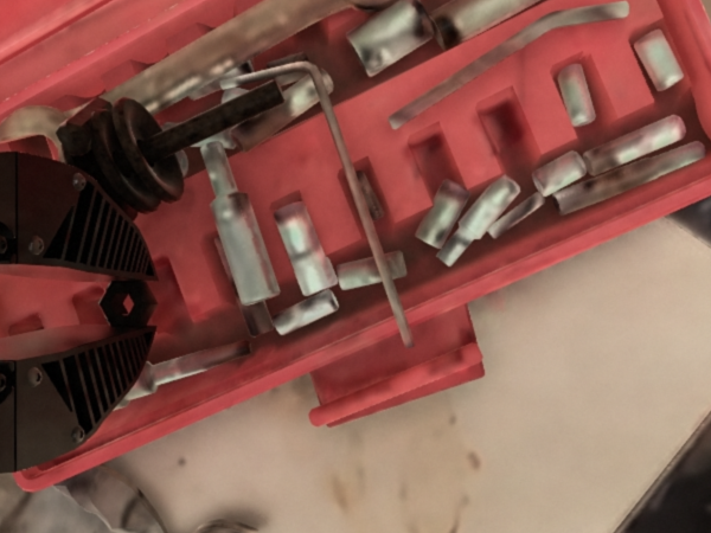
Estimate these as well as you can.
<question>depth from camera for the dark bolt at (128, 142)
No need to be exact.</question>
<answer>It's roughly 17cm from the lens.</answer>
<question>Give me the depth of the long hex key at (320, 92). No need to be exact.</question>
<answer>Its depth is about 19cm.</answer>
<question>Give me the range from the camera to the spot at pixel (219, 8). No need to be exact.</question>
<answer>Roughly 19cm.</answer>
<question>How far away from the viewer does the dark hexagonal nut at (125, 288) sit? No need to be exact.</question>
<answer>Somewhere near 17cm.</answer>
<question>Is the open end wrench at (155, 89) more than 13cm from where the picture was taken?</question>
<answer>Yes.</answer>
<question>the spot at pixel (5, 496) further from lens than the spot at pixel (161, 152)</question>
<answer>Yes.</answer>
<question>Less than 8cm from the camera: is that where the loose socket at (315, 303) is?</question>
<answer>No.</answer>
